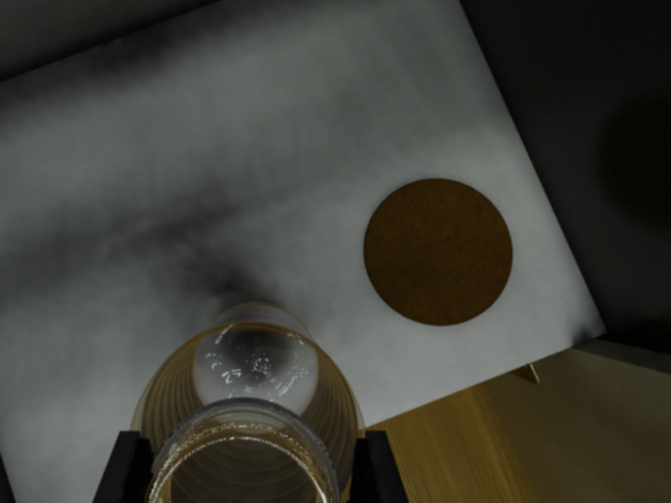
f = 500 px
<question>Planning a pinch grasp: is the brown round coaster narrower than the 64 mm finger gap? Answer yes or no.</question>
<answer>No</answer>
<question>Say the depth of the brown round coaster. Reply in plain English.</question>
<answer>304 mm from the camera.</answer>
